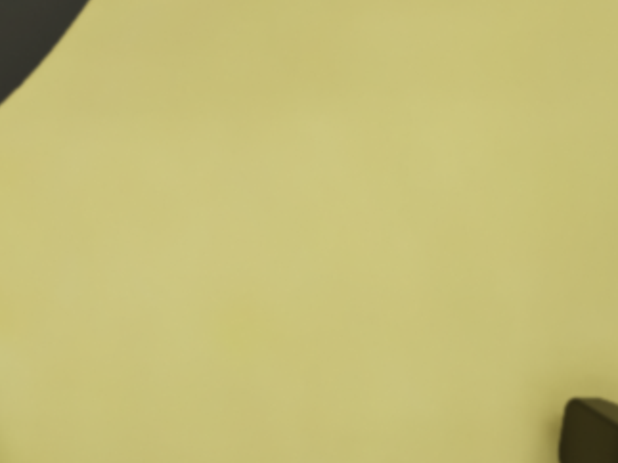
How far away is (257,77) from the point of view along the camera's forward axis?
0.114m

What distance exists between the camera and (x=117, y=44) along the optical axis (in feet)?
0.365

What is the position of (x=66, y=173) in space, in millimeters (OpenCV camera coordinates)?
(-36, -9, 109)

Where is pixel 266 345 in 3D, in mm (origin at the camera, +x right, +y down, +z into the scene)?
(-6, 17, 112)

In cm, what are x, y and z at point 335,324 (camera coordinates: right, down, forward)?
(0.4, 1.4, 11.3)

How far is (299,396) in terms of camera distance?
4.41 inches

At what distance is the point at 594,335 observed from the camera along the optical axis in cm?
11.8

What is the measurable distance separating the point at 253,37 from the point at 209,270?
3.5cm

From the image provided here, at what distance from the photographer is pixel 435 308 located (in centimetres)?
11.5

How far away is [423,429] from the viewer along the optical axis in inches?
4.49

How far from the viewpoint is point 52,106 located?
4.32 inches

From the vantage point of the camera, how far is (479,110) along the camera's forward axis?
0.386ft

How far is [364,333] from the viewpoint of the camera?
0.114 metres
